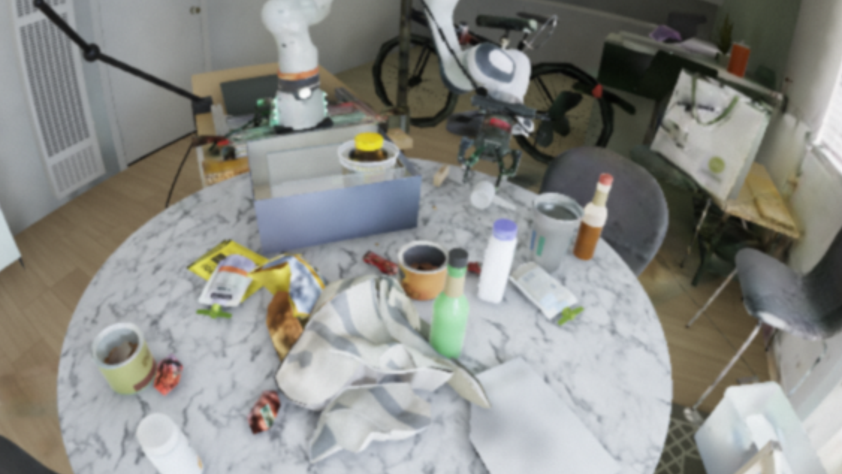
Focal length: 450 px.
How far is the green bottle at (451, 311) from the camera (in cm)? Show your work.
Actual size ≈ 4.7 cm
Edge pixels: (432, 308), (468, 314)
Apparent size = √((468 - 432)² + (314 - 308)²) = 36 px
Distance = focal length × actual size / apparent size = 450 × 4.7 / 36 = 58.8 cm
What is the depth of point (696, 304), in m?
1.888
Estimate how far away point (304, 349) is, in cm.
56.2
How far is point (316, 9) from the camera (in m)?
1.077
